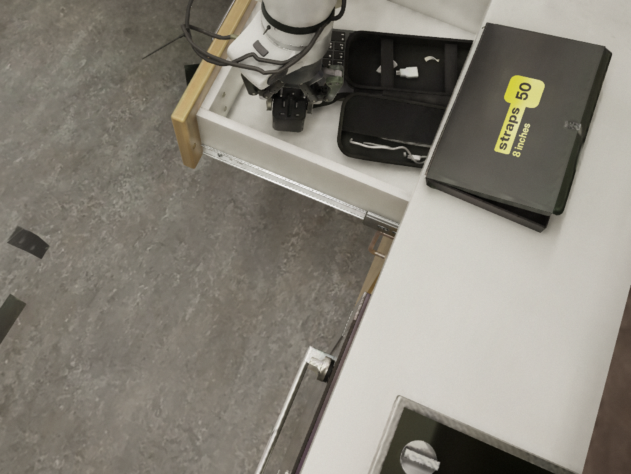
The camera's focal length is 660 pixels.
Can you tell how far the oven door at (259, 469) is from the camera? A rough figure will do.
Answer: 99 cm
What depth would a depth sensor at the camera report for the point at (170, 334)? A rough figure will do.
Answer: 162 cm
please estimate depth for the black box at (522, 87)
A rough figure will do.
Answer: 85 cm
